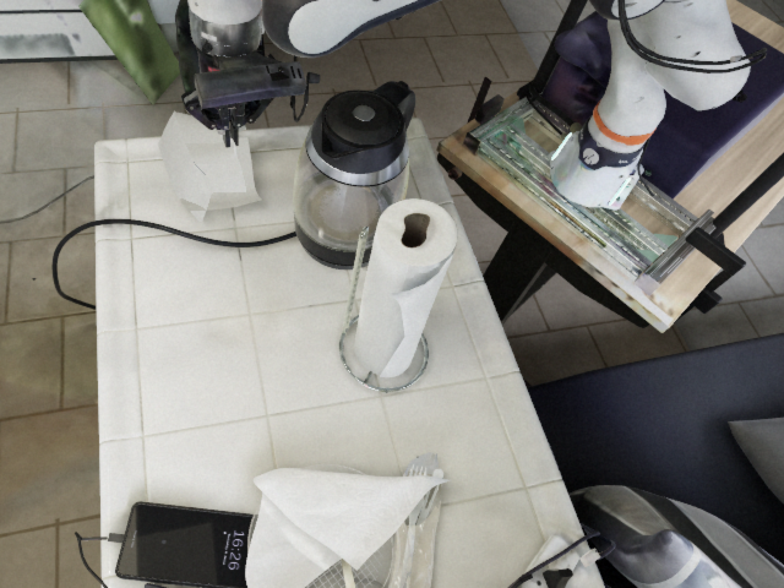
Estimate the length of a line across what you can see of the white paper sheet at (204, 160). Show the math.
Physical size ≈ 14.7 cm
Edge pixels: (167, 173), (248, 145)
Apparent size = √((248 - 167)² + (173 - 145)²) = 86 px
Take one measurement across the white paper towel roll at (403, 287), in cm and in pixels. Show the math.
Physical size ≈ 8.3 cm
Edge pixels: (366, 273), (434, 300)
Apparent size = √((434 - 366)² + (300 - 273)²) = 73 px
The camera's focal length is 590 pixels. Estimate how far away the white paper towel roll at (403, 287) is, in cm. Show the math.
Depth = focal length · physical size / apparent size = 590 · 8.3 / 73 = 67.1 cm
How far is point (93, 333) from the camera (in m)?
1.80
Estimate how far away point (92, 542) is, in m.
1.51
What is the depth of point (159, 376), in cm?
77.8
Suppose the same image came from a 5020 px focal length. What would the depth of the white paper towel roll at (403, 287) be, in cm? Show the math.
Depth = focal length · physical size / apparent size = 5020 · 8.3 / 73 = 570.8 cm
